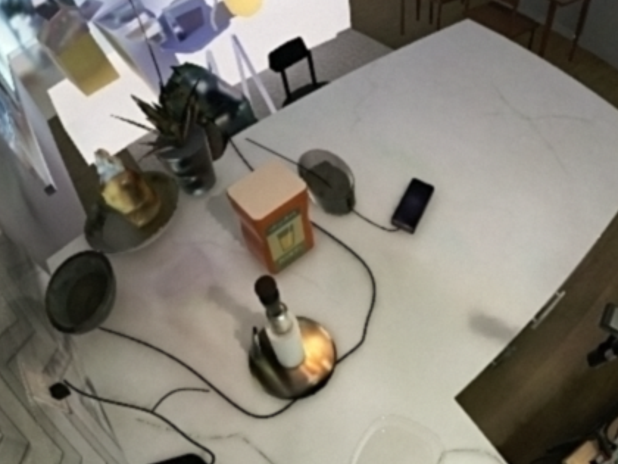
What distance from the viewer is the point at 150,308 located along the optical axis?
959 millimetres

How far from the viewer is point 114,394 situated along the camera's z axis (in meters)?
0.84

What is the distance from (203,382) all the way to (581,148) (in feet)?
4.27

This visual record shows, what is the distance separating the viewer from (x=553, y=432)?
1.49 m

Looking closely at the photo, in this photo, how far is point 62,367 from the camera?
74.5 centimetres

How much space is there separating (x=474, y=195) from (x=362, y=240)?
1.122 ft

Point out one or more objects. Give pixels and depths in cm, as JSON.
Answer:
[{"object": "clear plastic container", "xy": [415, 457], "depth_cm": 72.3}, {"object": "paper towel stand", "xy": [322, 351], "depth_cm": 85.4}, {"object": "orange container", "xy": [274, 215], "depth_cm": 82.7}, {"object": "aloe", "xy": [189, 142], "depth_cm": 106.4}]

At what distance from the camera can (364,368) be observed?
2.756 ft

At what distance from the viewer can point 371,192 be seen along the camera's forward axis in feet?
3.64

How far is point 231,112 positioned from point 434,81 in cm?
69.9

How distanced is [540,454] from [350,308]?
1281 mm

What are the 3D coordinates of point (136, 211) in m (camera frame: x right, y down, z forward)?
(-0.440, -0.059, 1.024)

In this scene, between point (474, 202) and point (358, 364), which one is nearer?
point (358, 364)

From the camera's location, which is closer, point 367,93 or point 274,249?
point 274,249

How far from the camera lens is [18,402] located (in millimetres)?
495

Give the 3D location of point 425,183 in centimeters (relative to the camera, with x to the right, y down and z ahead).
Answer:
(30.5, -12.9, 107.7)

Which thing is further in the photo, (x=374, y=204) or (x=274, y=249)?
(x=374, y=204)

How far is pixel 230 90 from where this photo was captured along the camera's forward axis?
51.47 inches
